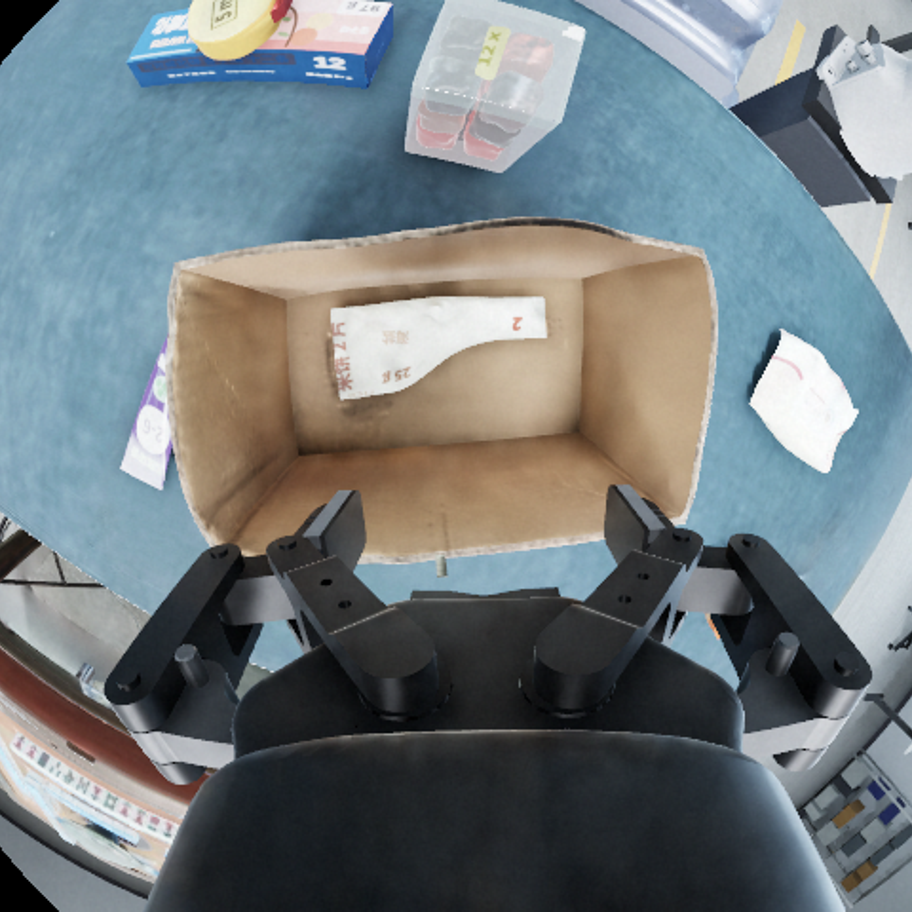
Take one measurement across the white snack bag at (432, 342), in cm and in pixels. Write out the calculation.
Actual size ≈ 15.0 cm
Edges: (334, 354), (545, 329)
Size in the image = sqrt((545 - 334)^2 + (354 - 329)^2) = 212 px
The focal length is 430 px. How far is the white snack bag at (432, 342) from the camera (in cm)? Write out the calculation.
Distance = focal length * actual size / size in the image = 430 * 15.0 / 212 = 30.4 cm
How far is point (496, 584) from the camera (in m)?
0.379
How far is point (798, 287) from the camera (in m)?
0.343
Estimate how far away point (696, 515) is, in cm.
39.7
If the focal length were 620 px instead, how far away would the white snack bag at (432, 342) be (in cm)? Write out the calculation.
Distance = focal length * actual size / size in the image = 620 * 15.0 / 212 = 43.9 cm
